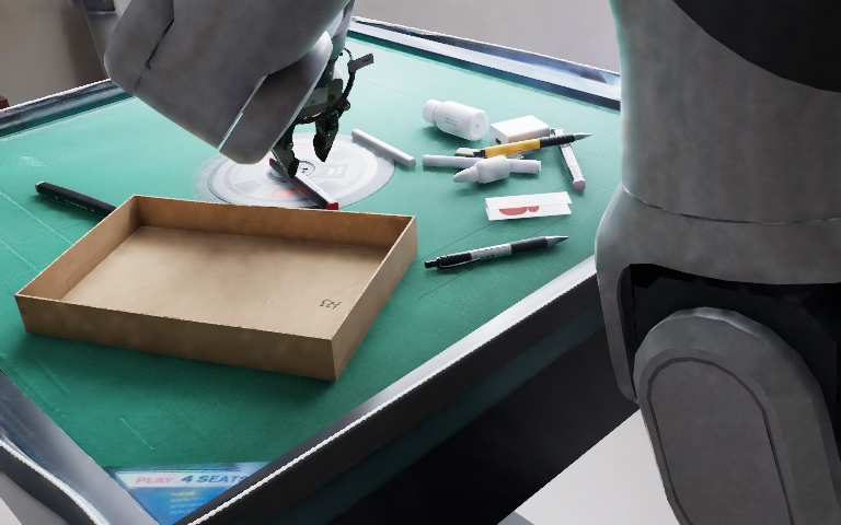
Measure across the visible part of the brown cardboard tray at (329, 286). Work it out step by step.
Actual size ≈ 32.9 cm
Edges: (40, 273), (388, 299)
Size in the image = √((388 − 40)² + (299 − 273)²) = 349 px
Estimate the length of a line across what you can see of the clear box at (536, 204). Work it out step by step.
Actual size ≈ 9.1 cm
Edges: (486, 209), (571, 202)
Size in the image = √((571 − 486)² + (209 − 202)²) = 85 px
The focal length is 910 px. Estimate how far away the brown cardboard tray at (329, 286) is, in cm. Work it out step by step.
Distance = focal length × actual size ÷ size in the image = 910 × 32.9 ÷ 349 = 85.8 cm
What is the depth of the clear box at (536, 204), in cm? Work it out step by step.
Distance = focal length × actual size ÷ size in the image = 910 × 9.1 ÷ 85 = 97.4 cm
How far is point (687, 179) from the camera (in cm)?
56.9
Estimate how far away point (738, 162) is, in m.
0.543
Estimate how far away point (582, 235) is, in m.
0.925
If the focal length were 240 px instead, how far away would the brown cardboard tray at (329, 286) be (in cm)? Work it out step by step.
Distance = focal length × actual size ÷ size in the image = 240 × 32.9 ÷ 349 = 22.6 cm
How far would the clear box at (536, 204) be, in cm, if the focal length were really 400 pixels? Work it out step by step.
Distance = focal length × actual size ÷ size in the image = 400 × 9.1 ÷ 85 = 42.8 cm
